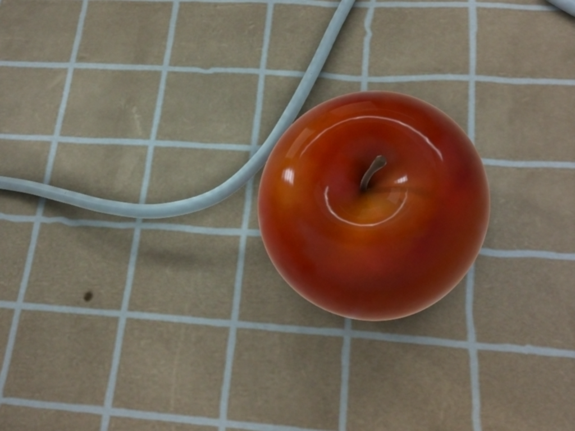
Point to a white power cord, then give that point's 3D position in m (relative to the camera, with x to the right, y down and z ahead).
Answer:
(70, 197), at (-0.093, -0.008, 0.230)

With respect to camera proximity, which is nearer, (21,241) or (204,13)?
(21,241)

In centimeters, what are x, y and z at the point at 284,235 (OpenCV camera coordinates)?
(-0.1, 0.6, 16.7)

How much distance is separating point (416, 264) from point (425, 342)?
2.75 inches

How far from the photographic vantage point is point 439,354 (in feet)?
0.69

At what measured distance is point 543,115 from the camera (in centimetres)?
23.4

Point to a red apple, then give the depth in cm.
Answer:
(343, 233), 15.8 cm

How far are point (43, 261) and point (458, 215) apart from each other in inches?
7.07

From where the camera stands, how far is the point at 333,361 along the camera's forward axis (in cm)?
21.5

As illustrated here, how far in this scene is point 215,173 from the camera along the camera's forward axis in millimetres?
241

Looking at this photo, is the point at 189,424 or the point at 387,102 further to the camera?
the point at 189,424

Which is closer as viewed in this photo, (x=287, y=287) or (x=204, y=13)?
(x=287, y=287)

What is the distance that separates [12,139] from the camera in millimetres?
256

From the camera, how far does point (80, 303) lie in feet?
0.76

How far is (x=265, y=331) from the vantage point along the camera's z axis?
22.1 cm

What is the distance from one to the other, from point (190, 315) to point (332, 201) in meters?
0.10

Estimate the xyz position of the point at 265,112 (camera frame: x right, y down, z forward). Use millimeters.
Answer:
(-10, -48, 247)

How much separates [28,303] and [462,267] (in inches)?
7.15

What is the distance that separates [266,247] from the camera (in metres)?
0.18
